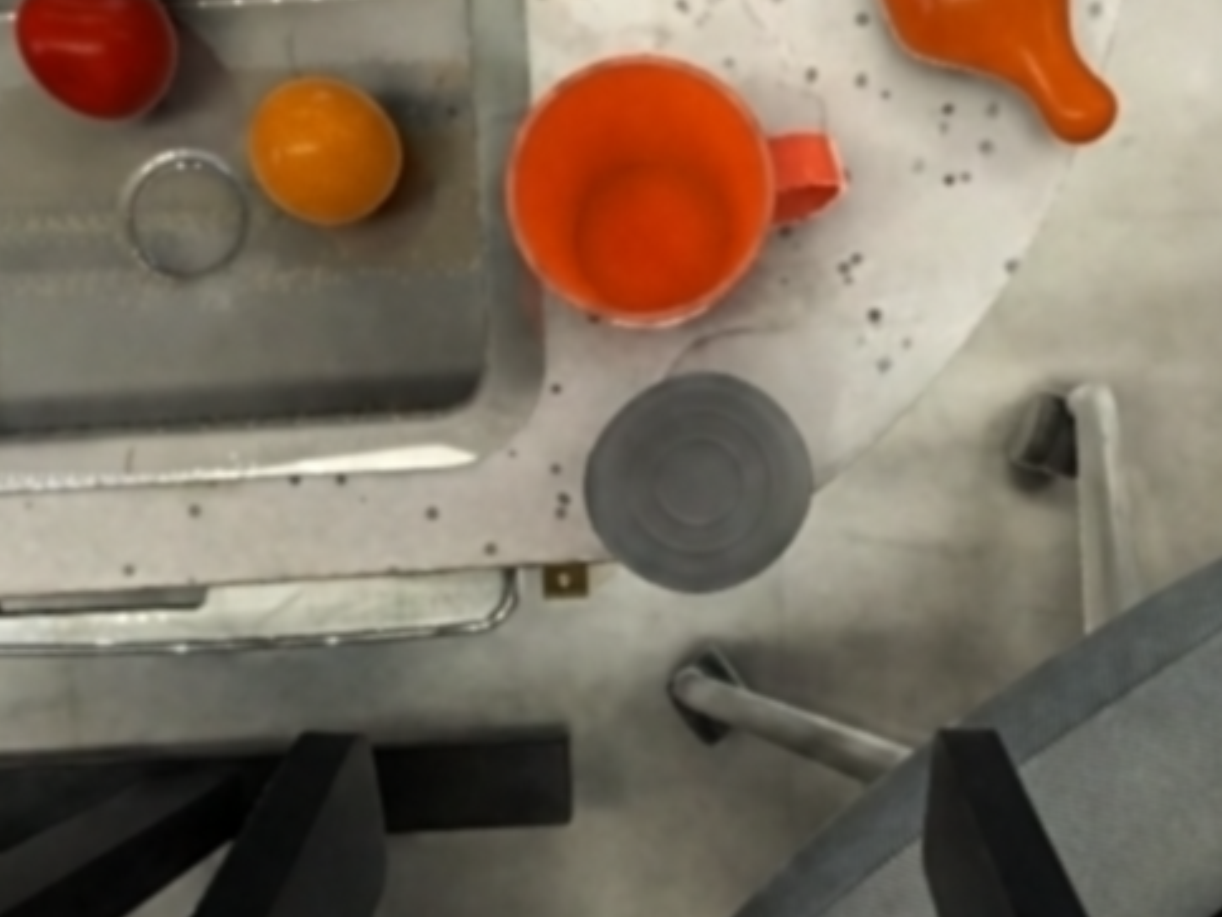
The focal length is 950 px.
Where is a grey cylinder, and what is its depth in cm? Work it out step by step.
Location: (698, 455)
Edges: (620, 563), (778, 404)
Size in pixels = √((778 - 620)² + (563 - 404)²) = 224 px
Actual size ≈ 4.3 cm
Depth = focal length × actual size / size in pixels = 950 × 4.3 / 224 = 18.2 cm
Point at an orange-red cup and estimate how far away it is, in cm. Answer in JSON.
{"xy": [599, 218], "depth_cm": 24.2}
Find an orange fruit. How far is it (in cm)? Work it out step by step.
Location: (319, 178)
Edges: (275, 199), (373, 101)
Size in pixels = √((373 - 275)² + (199 - 101)²) = 139 px
Actual size ≈ 4.2 cm
Depth = focal length × actual size / size in pixels = 950 × 4.2 / 139 = 28.7 cm
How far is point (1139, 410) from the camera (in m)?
0.801
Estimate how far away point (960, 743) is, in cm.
10.3
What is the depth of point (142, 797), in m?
0.711
